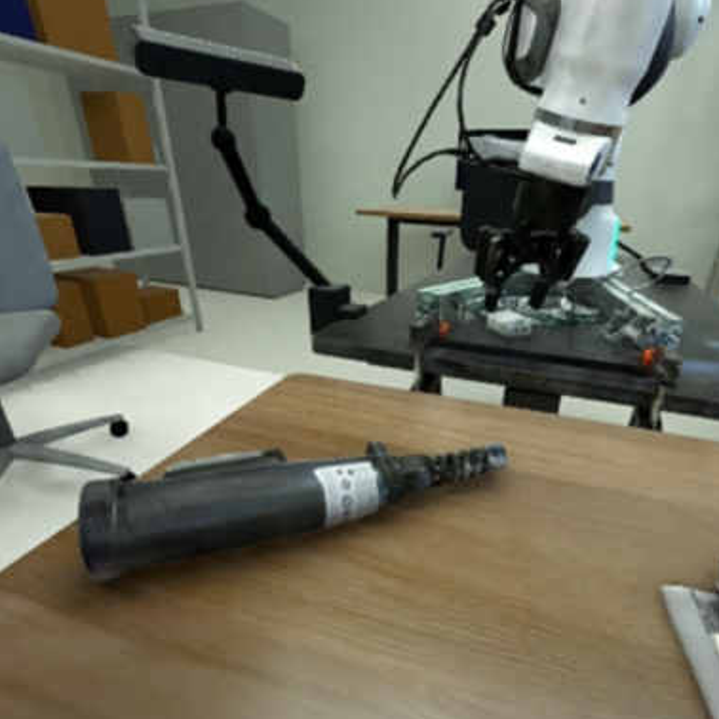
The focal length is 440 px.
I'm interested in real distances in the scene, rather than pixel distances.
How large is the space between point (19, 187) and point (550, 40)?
5.366 ft

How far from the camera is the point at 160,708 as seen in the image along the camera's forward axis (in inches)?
6.93

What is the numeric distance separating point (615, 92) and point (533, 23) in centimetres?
10.8

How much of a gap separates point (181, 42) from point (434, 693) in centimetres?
57.8

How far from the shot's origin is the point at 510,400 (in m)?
0.58

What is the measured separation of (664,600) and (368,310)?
58.8 centimetres

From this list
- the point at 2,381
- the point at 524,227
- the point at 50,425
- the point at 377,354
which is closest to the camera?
the point at 524,227

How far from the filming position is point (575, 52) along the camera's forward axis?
39.2 cm

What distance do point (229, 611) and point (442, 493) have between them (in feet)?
0.49

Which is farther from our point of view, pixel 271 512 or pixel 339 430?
pixel 339 430

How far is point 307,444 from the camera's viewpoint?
360 millimetres

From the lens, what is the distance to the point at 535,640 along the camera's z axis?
0.617 feet

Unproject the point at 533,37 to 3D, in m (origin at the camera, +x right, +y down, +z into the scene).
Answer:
(0.174, -0.302, 0.433)

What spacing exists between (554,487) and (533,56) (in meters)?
0.41

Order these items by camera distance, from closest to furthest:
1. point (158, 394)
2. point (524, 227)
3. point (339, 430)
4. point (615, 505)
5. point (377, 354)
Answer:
point (615, 505), point (339, 430), point (524, 227), point (377, 354), point (158, 394)

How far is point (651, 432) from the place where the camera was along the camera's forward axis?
1.172ft

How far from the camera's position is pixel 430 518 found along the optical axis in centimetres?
27.0

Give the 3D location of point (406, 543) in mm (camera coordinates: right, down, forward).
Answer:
(31, 113, 252)

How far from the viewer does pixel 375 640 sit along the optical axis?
0.641 ft

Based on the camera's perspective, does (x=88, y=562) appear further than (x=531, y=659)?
Yes

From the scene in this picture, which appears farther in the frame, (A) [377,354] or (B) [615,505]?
(A) [377,354]

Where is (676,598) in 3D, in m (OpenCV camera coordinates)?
(0.167, 0.126, 0.199)

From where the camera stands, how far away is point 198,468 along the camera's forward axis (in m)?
0.26
